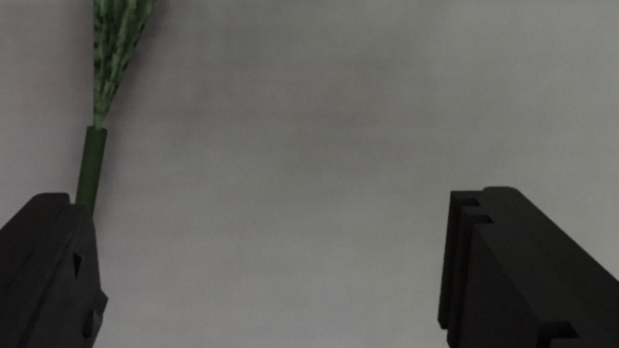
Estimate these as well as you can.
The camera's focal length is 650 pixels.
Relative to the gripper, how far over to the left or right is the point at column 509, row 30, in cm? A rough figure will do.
5 right
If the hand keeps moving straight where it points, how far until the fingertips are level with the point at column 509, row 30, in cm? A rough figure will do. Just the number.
7
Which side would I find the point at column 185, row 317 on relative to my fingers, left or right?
left
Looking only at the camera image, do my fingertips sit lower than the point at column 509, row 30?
yes
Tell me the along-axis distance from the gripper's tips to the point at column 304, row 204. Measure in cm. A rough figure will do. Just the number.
7
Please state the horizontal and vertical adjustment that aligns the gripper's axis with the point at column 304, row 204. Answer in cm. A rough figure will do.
1 right, then 3 down
